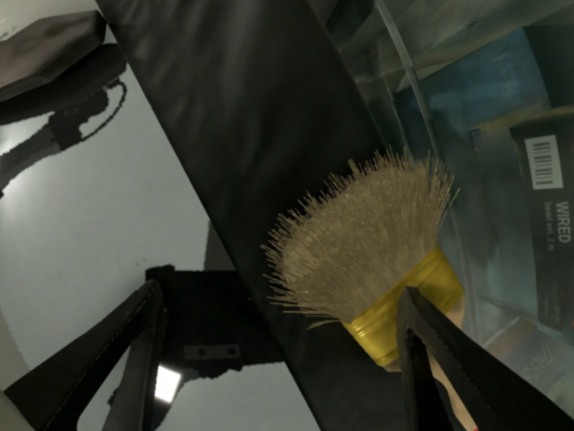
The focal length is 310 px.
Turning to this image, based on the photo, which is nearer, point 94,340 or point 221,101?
point 94,340

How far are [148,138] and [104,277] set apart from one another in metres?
0.057

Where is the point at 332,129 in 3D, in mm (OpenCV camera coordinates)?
(16, -31, 107)

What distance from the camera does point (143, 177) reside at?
10.5 centimetres

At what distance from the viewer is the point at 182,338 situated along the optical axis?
11.3 centimetres

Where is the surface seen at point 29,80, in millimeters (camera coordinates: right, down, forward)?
(-96, -48, 78)

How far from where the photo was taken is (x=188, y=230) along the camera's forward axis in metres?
0.110

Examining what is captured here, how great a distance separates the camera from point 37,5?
0.087m

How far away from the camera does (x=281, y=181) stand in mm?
105

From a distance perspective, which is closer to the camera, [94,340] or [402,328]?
[94,340]

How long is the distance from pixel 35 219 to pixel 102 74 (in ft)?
0.218

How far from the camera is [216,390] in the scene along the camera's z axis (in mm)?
118

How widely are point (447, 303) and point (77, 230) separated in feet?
0.495

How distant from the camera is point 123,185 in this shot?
104 millimetres

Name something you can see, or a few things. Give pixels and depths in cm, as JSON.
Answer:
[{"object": "wide paint brush", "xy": [338, 273], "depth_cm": 9.6}, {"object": "red handled pliers", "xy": [18, 53], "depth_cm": 7.4}]

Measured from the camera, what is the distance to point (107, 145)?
102 mm

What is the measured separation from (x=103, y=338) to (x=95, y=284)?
0.051 m
